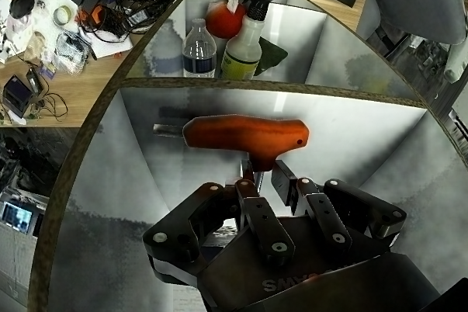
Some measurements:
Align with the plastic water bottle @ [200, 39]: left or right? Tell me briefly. Left, I think.
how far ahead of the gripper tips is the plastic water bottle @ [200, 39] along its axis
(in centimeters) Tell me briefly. 22.8 cm ahead.
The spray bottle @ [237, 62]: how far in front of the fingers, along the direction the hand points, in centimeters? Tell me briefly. 22.5 cm forward.
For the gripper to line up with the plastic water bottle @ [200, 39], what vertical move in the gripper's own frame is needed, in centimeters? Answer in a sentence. Move 14.1 cm up.
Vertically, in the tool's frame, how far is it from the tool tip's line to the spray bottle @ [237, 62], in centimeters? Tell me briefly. A correction of 9.7 cm up.
